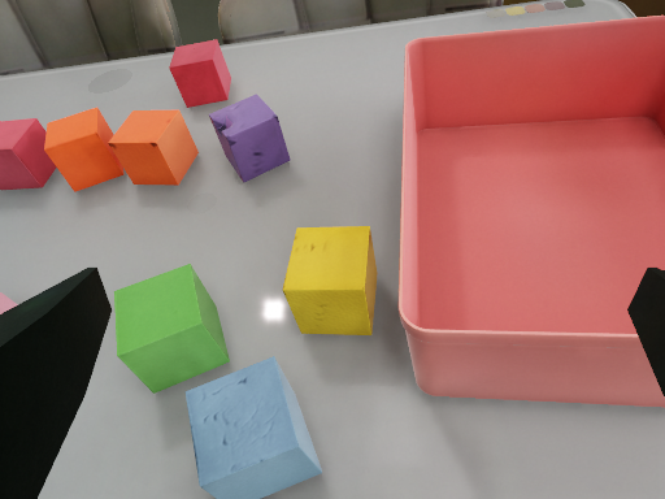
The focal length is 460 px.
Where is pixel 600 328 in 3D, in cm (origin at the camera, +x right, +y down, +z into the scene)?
(19.2, 5.6, 33.0)

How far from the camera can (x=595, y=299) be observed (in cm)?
34.5

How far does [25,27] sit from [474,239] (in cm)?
101.1

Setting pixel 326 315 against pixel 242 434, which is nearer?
pixel 242 434

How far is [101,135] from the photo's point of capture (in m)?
0.516

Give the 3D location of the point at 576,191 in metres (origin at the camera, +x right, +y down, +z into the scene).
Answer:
(0.221, -0.052, 0.418)

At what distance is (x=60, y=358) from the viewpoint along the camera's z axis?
0.071m

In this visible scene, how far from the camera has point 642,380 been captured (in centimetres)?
26.1

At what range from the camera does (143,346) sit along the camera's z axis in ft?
1.024

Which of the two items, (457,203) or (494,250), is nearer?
(494,250)

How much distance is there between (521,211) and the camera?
16.23 inches

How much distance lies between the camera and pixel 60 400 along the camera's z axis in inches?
2.81

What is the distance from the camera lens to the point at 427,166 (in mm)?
469

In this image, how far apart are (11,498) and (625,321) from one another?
0.369 m

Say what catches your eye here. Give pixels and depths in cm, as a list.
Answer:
- purple block [243, 122]: 47.2 cm
- yellow block [324, 303]: 33.2 cm
- green block [160, 350]: 32.1 cm
- orange block [153, 143]: 47.4 cm
- red block [209, 72]: 59.1 cm
- blue block [266, 432]: 26.1 cm

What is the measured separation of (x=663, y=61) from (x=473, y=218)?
23.4 centimetres

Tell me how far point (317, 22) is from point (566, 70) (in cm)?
59.2

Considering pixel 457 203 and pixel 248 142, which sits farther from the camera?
pixel 248 142
